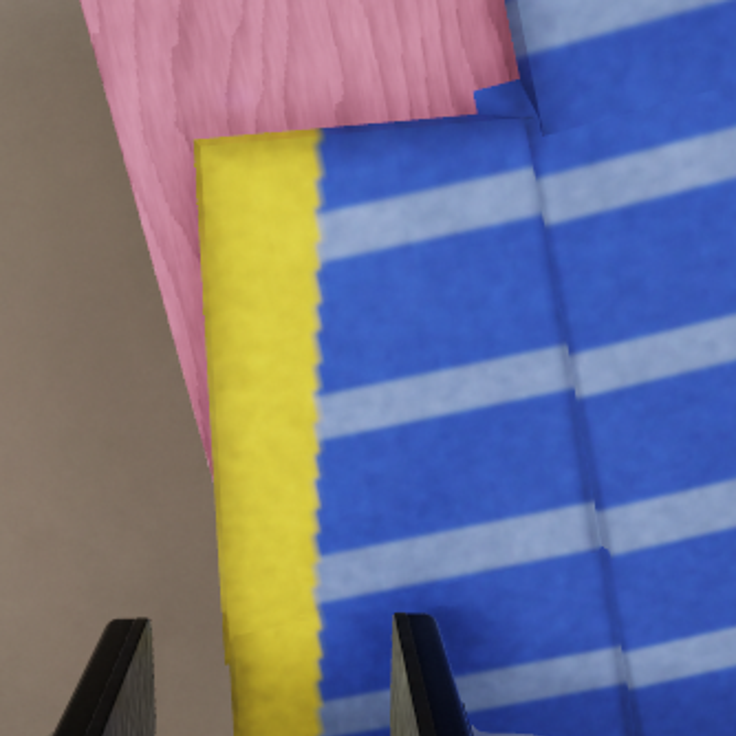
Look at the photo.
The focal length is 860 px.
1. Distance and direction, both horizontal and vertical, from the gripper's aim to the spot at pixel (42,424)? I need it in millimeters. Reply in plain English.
The move is 71 mm to the left and 9 mm up.
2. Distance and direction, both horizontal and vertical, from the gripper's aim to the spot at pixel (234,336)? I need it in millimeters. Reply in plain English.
The move is 5 mm to the left and 51 mm up.
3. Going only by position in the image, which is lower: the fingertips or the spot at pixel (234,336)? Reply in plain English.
The fingertips are lower in the image.
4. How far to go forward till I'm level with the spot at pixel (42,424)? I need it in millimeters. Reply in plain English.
About 120 mm.
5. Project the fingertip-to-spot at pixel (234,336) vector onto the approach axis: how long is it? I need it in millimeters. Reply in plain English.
Around 6 mm forward.
